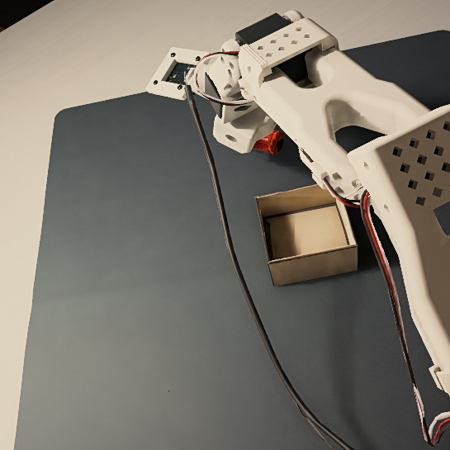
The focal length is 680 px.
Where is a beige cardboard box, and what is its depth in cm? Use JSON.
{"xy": [308, 237], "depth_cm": 53.6}
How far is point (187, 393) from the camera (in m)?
0.492
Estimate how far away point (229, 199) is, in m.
0.588
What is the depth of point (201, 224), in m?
0.580
